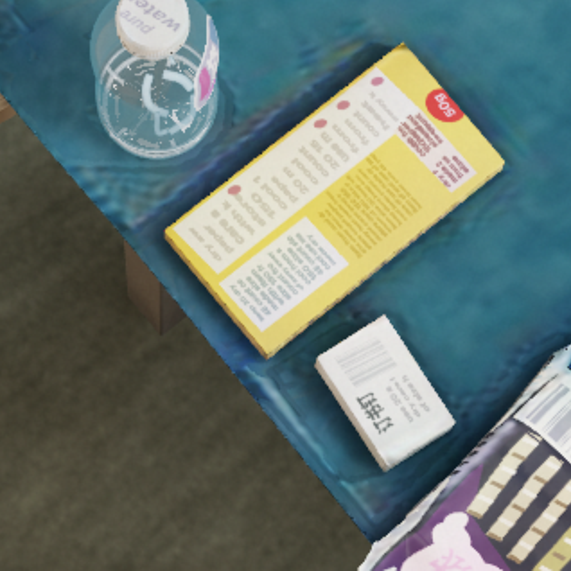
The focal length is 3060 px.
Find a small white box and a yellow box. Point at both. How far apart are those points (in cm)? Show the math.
Small white box: at (395, 413), depth: about 147.6 cm
Yellow box: at (313, 210), depth: about 150.3 cm
Difference in the image plane: about 10.6 cm
Depth difference = 150.3 - 147.6 = 2.7 cm
Straight-line distance = sqrt(difference in the image plane^2 + depth difference^2) = sqrt(10.6^2 + 2.7^2) = 10.9 cm
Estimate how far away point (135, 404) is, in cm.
223.7
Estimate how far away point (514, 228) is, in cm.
152.6
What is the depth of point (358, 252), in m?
1.500
